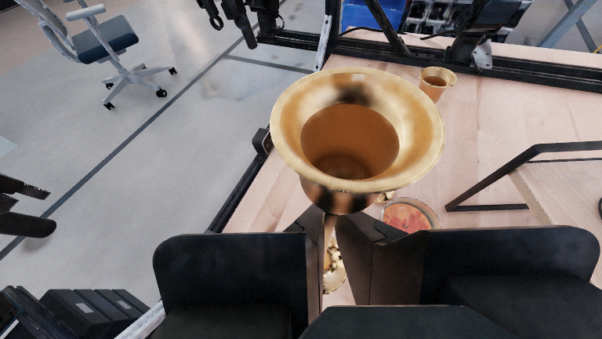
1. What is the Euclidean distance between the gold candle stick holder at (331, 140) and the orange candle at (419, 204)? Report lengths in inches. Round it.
11 in
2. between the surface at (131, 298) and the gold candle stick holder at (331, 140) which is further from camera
It's the surface at (131, 298).
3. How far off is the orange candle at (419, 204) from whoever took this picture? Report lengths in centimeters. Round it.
29 cm from the camera.
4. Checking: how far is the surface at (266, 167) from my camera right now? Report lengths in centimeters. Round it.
Its depth is about 44 cm.
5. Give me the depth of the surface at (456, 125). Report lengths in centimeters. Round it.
That's 46 cm.
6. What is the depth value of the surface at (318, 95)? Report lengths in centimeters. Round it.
The camera is 5 cm from the surface at (318, 95).
